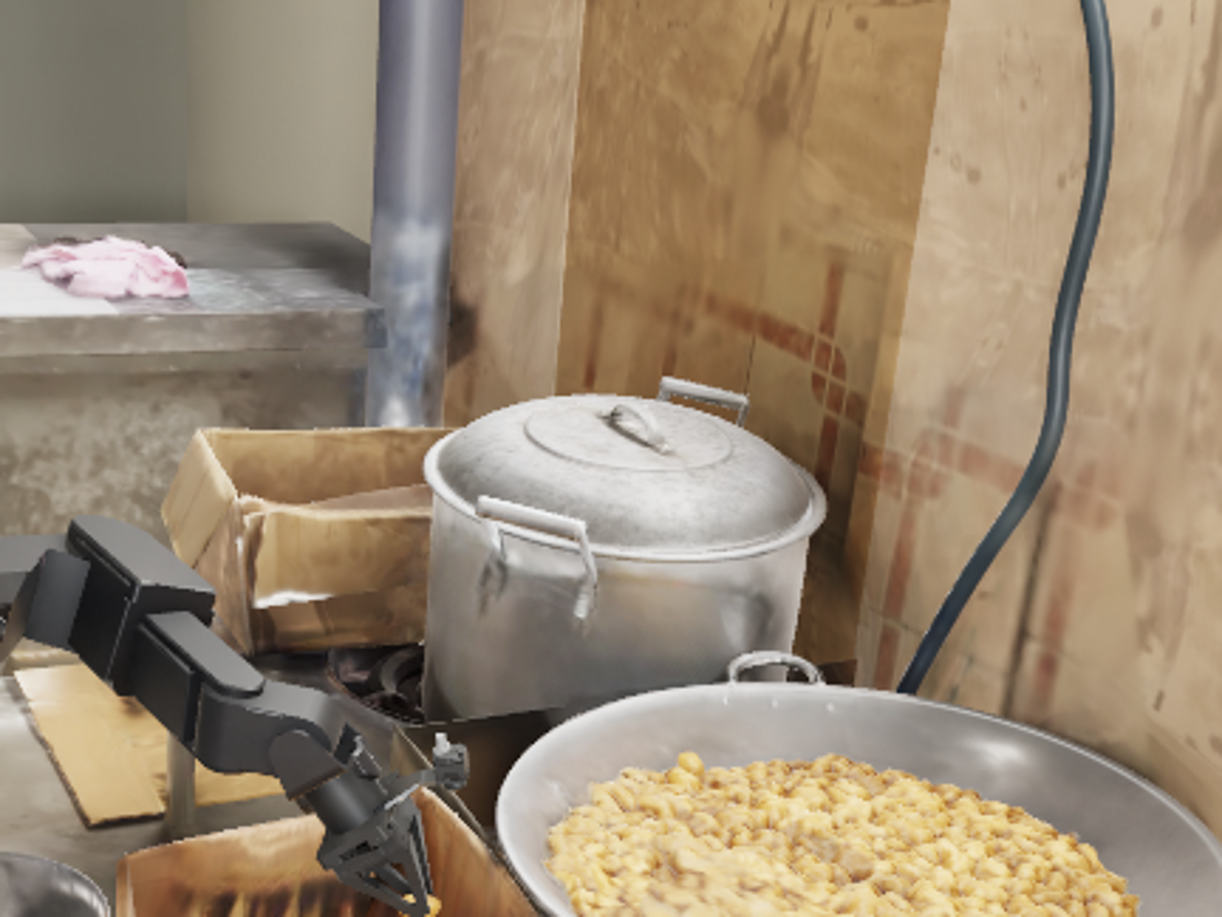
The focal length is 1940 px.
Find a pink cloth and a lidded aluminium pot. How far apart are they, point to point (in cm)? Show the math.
Pink cloth: at (125, 267), depth ≈ 288.3 cm
Lidded aluminium pot: at (674, 505), depth ≈ 188.8 cm
Gap in the image plane ≈ 85.8 cm
Depth gap = 288.3 − 188.8 = 99.5 cm
Straight-line distance = √(gap in the image plane² + depth gap²) = √(85.8² + 99.5²) = 131.4 cm
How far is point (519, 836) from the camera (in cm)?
162.5
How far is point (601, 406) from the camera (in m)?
2.093
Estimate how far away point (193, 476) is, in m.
2.362
